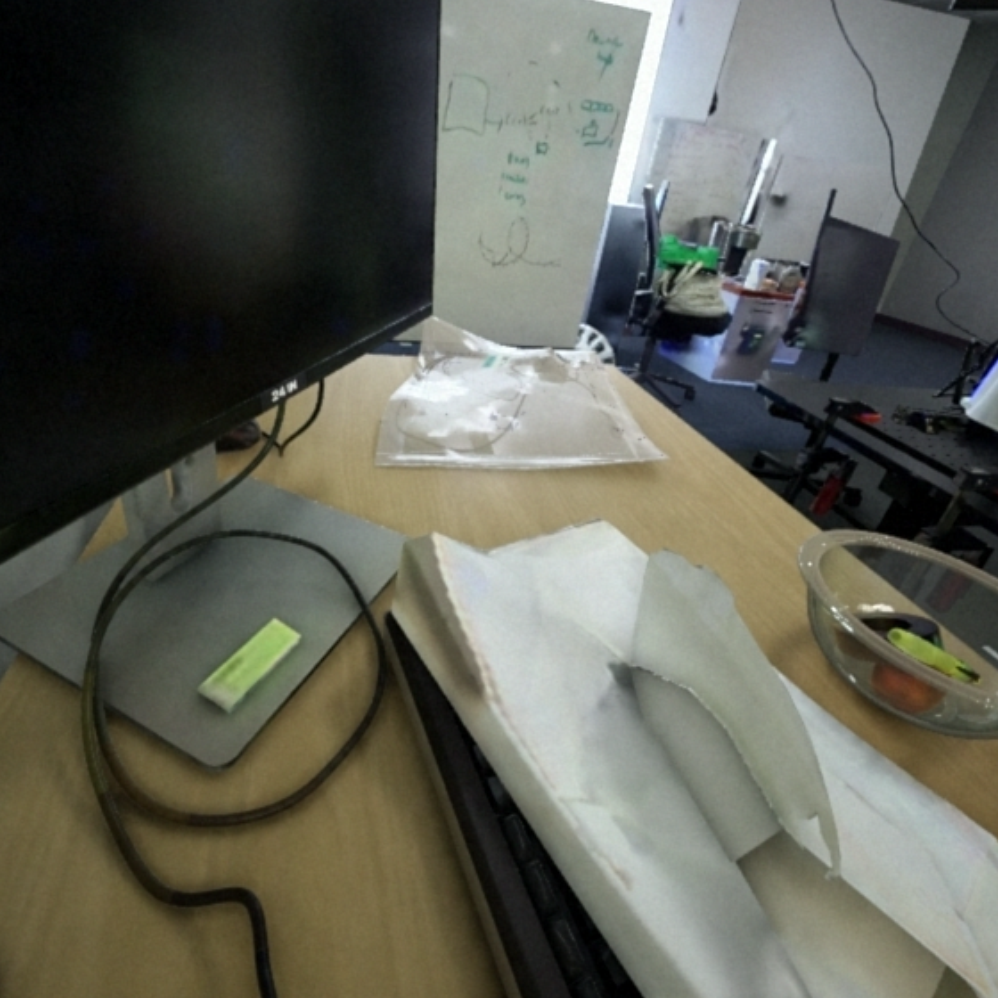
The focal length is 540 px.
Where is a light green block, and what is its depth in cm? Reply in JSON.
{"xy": [253, 670], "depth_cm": 34.7}
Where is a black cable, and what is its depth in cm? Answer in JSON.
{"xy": [150, 806], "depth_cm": 27.6}
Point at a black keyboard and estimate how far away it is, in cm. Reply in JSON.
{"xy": [512, 867], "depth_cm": 25.3}
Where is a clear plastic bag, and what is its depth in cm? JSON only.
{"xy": [560, 412], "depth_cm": 75.5}
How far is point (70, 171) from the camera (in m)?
0.195
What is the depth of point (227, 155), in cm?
26.4
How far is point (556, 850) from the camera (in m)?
0.252
